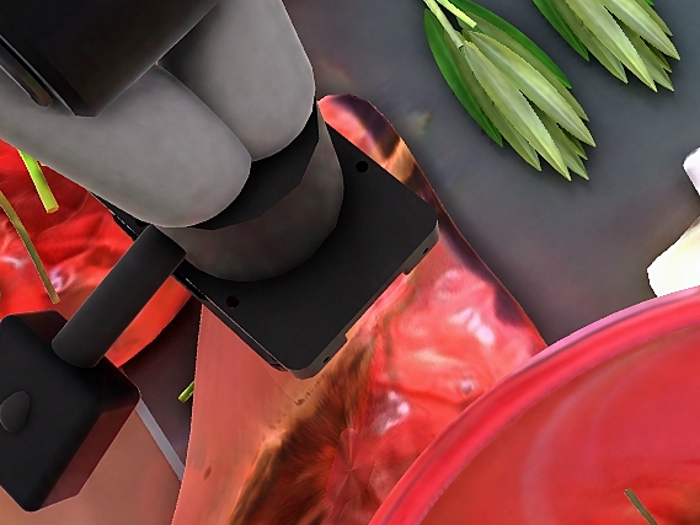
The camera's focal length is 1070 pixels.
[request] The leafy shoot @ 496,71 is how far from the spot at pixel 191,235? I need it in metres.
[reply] 0.23
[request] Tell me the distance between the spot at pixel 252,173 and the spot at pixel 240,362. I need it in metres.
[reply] 0.17
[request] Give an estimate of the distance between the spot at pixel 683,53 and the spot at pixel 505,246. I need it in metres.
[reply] 0.13
